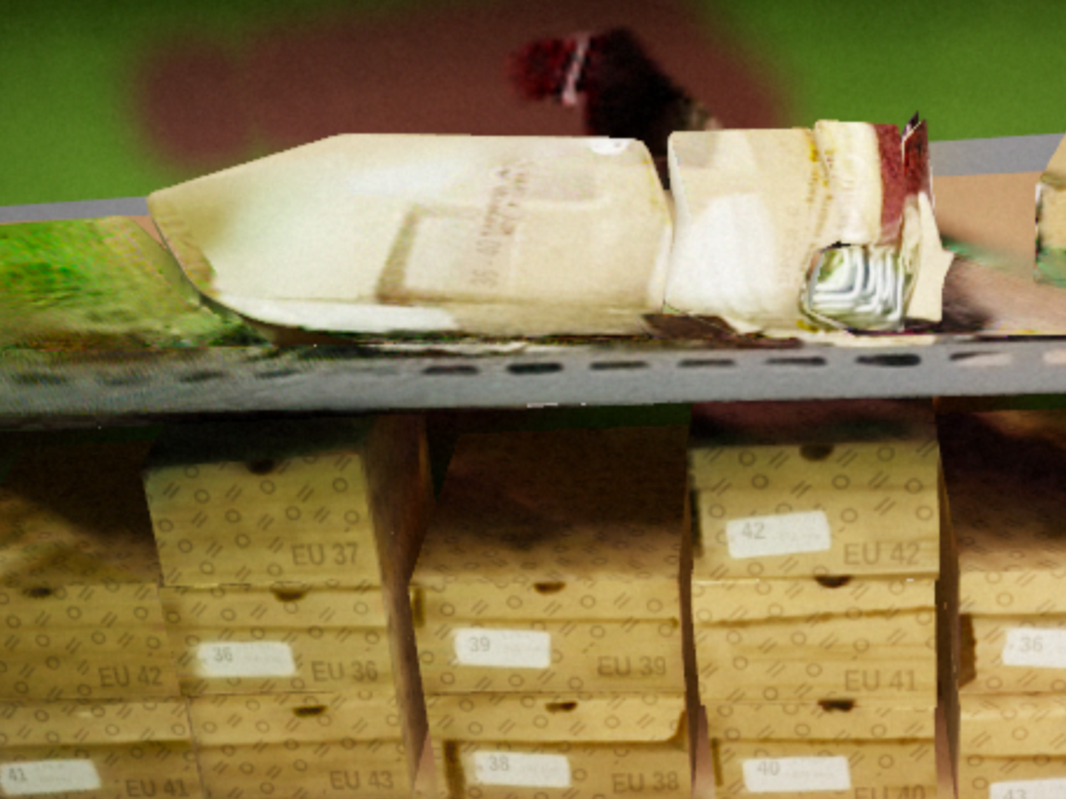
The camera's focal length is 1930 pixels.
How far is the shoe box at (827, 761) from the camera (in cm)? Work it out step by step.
Actual span ≈ 15.2 cm
Edge pixels: (712, 761), (934, 761)
Apparent span = 934 − 712 = 222 px
Distance = focal length × actual span / apparent span = 1930 × 15.2 / 222 = 132.1 cm
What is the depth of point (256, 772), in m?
1.455
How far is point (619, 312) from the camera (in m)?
1.141
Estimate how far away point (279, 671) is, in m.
1.407
